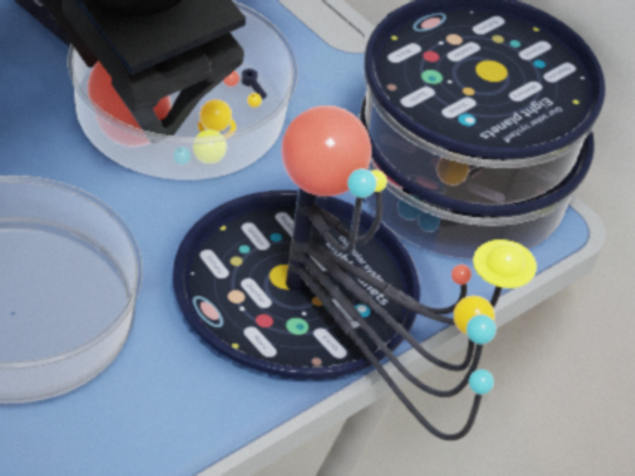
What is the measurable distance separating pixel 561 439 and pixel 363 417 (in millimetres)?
160

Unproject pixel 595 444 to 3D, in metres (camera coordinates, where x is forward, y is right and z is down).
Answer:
(1.094, 0.171, 0.126)

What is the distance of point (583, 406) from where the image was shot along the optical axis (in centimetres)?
108.8

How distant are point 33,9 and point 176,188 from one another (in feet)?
0.536

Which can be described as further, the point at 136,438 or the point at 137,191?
the point at 137,191

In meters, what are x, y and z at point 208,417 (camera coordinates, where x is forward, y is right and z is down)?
(0.849, -0.052, 0.085)

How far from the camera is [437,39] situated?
37.05 inches

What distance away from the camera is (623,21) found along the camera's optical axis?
92.2cm

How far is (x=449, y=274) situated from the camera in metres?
0.930

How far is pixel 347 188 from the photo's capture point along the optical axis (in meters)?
0.834

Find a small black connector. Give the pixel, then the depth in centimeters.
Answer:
[252,75], 101.2 centimeters

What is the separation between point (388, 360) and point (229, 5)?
192 millimetres

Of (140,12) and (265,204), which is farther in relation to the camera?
(265,204)

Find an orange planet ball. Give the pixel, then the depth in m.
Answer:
(216, 110), 0.969 m

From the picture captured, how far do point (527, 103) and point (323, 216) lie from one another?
0.426ft

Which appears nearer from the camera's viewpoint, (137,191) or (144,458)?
(144,458)

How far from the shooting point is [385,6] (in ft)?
3.549

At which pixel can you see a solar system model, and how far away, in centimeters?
(281, 249), 92.6 centimeters

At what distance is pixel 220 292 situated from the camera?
2.956 ft

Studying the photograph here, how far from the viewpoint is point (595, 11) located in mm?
936
